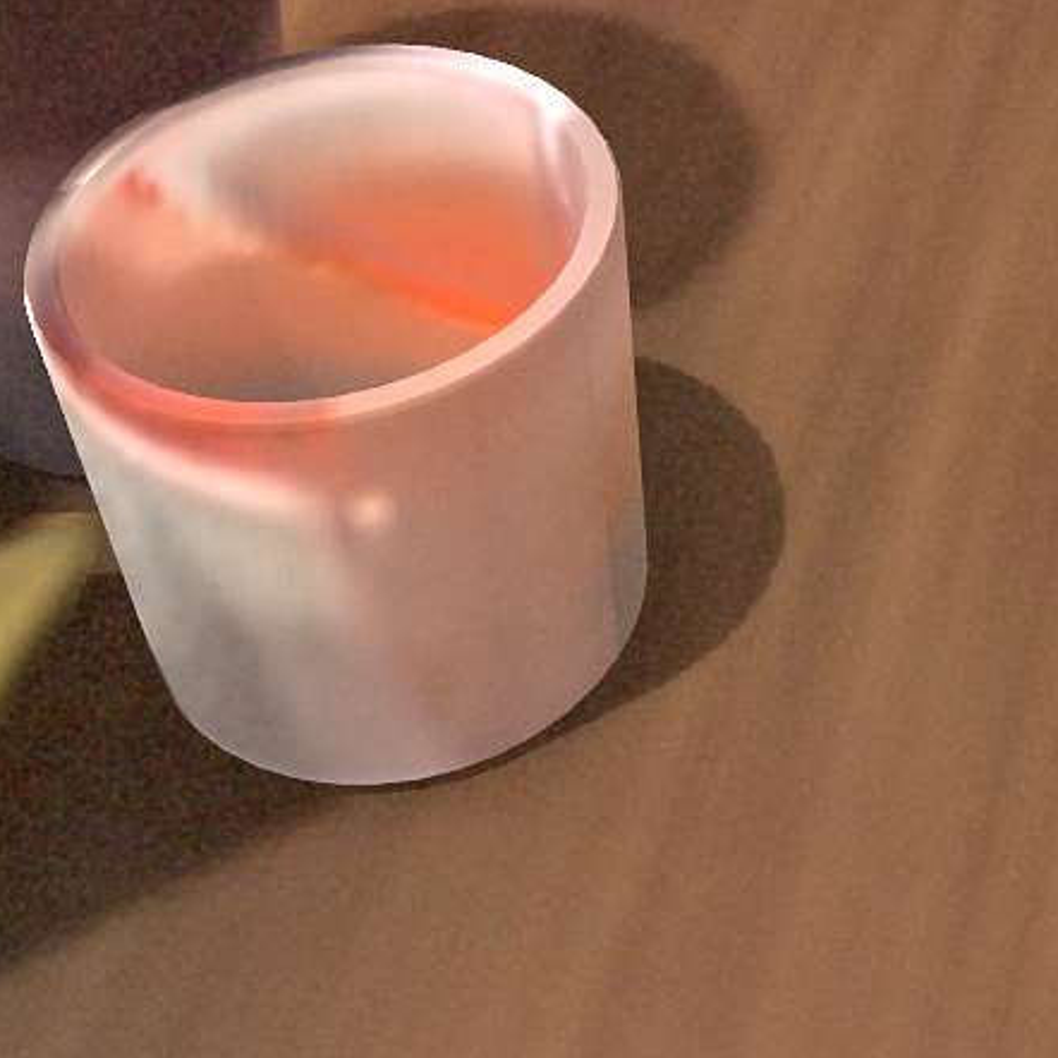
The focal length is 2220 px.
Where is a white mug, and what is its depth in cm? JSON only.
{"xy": [424, 563], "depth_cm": 23.2}
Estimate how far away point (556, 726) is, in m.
0.26
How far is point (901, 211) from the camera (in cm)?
32.7
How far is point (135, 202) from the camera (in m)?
0.26
